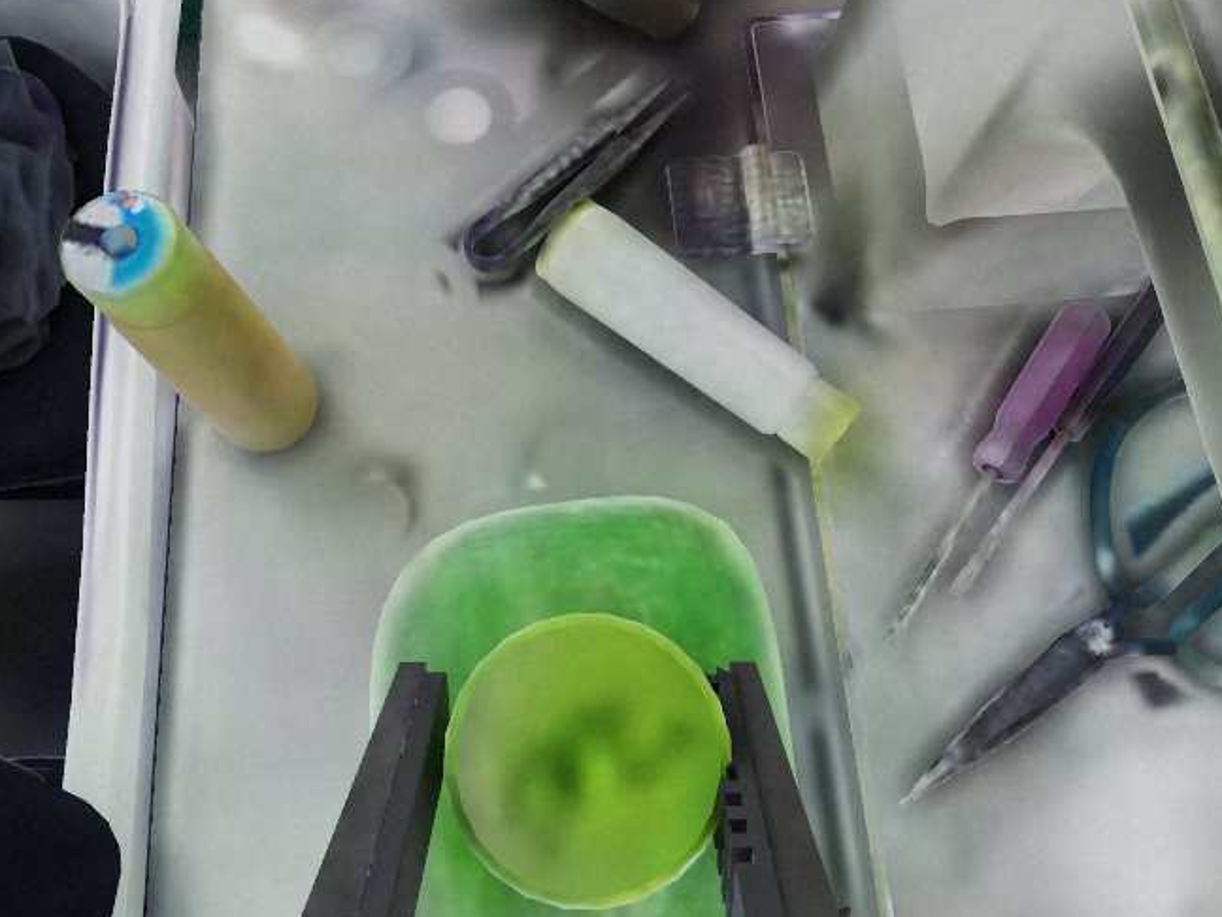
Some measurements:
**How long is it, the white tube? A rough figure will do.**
12 cm

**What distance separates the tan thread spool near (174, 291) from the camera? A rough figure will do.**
25 cm

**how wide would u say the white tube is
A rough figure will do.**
3 cm

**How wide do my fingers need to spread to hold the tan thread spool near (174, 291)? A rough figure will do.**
3 cm

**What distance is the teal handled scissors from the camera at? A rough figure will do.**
32 cm

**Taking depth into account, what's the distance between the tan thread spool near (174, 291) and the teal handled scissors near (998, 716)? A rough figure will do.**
28 cm

